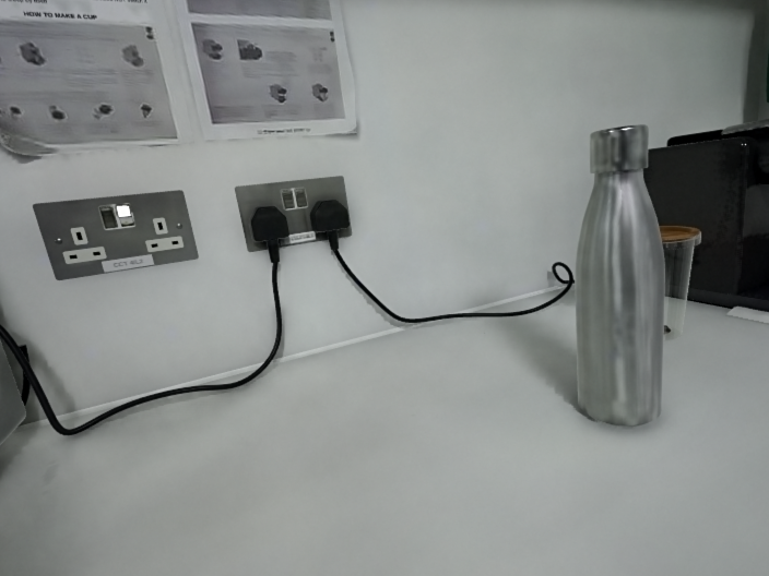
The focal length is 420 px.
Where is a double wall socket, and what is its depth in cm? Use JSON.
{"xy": [168, 231], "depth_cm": 51.4}
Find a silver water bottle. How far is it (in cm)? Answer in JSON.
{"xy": [626, 314], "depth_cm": 33.5}
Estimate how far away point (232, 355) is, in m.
0.573
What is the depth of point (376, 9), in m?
0.580
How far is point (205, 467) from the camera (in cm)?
37.6
